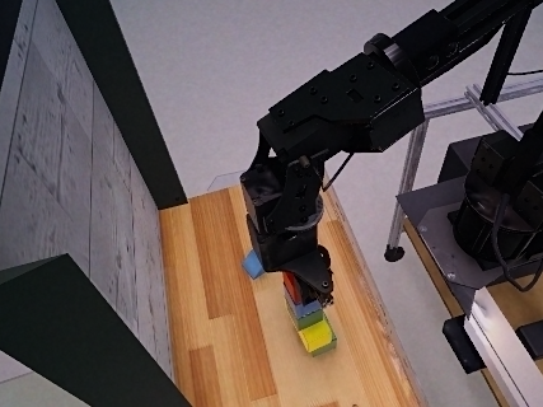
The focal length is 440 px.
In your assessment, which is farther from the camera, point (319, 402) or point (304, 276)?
point (319, 402)

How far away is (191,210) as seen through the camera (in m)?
0.64

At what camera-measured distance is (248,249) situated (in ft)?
1.92

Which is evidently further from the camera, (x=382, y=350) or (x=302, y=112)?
(x=382, y=350)

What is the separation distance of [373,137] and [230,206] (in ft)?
1.36

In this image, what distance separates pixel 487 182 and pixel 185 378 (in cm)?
40.4

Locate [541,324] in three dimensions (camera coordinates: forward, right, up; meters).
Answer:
(0.812, 0.509, -0.229)

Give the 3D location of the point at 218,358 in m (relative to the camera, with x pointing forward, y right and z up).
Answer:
(0.499, -0.061, -0.176)

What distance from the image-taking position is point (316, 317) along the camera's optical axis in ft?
1.44

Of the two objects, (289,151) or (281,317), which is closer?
(289,151)

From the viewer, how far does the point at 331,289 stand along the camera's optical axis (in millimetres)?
319

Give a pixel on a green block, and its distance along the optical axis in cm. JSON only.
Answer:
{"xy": [304, 322], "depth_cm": 43.7}

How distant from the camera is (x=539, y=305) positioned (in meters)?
0.87

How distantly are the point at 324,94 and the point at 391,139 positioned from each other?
0.04 metres

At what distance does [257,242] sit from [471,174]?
12.29 inches

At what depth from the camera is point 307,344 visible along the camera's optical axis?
448 mm

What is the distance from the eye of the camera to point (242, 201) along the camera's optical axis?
2.094 feet

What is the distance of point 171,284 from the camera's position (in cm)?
56.5
